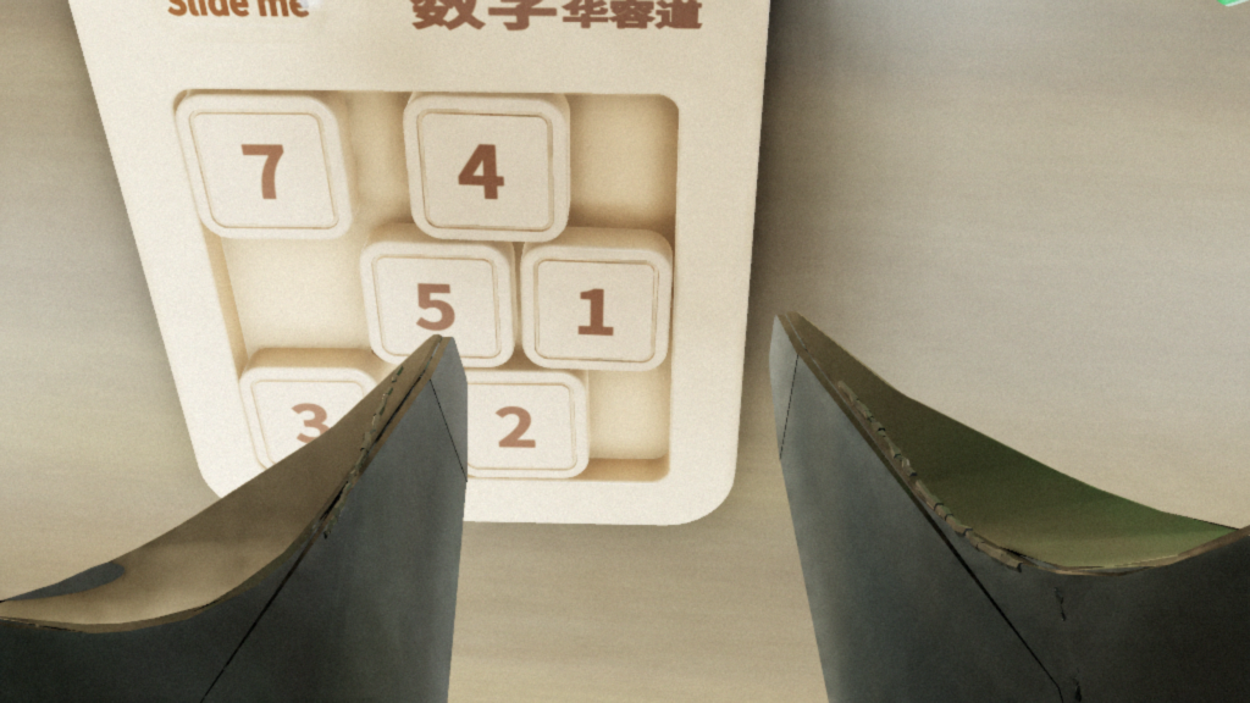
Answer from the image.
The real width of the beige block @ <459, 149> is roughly 28 mm.
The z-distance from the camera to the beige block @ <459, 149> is 202 mm.
